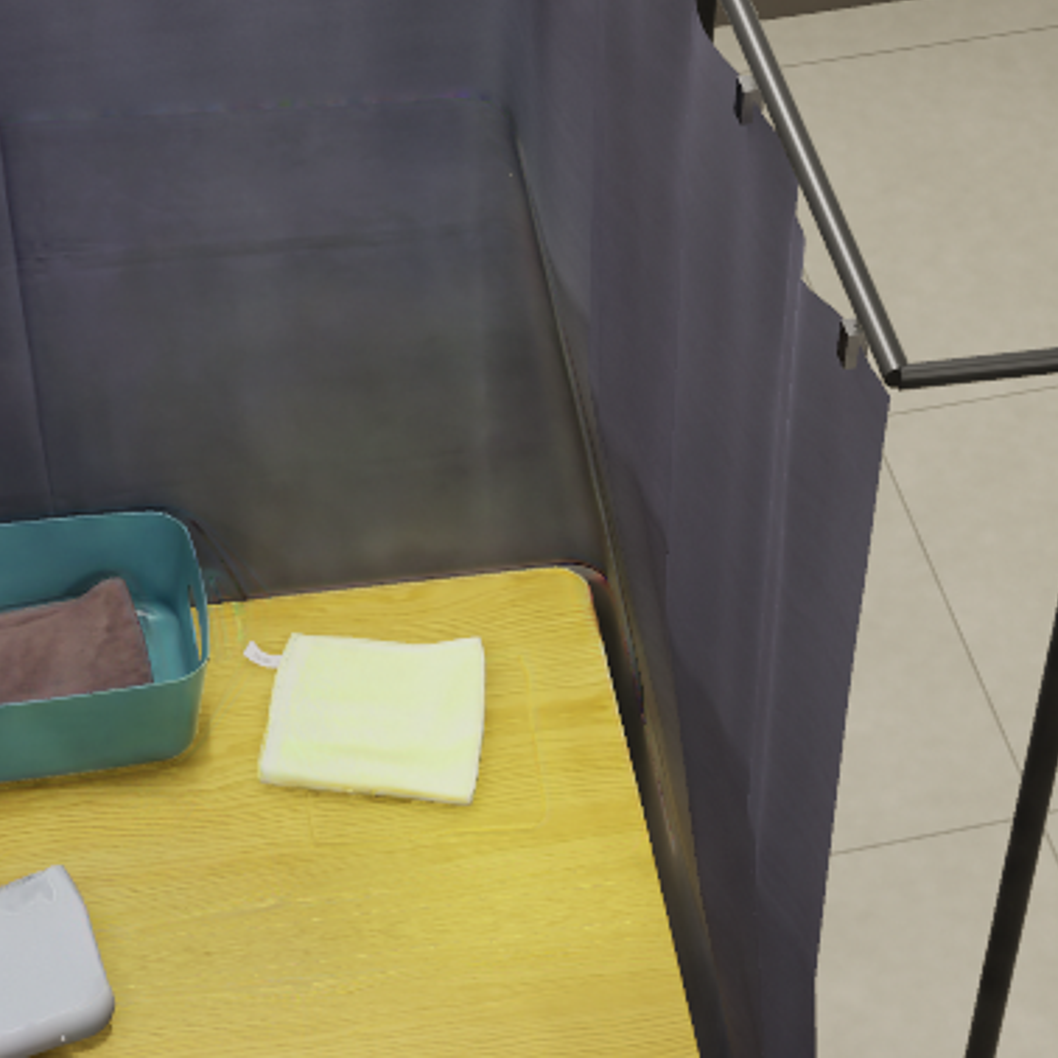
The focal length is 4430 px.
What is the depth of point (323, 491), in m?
3.891
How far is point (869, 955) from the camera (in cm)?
465.5
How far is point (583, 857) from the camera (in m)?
3.786
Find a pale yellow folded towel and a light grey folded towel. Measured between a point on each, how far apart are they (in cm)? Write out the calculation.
Pale yellow folded towel: at (368, 734), depth ≈ 383.9 cm
Light grey folded towel: at (6, 969), depth ≈ 362.9 cm
Offset in the image plane ≈ 33.5 cm
Depth offset = 383.9 − 362.9 = 21.0 cm
Distance = √(offset in the image plane² + depth offset²) = √(33.5² + 21.0²) = 39.5 cm
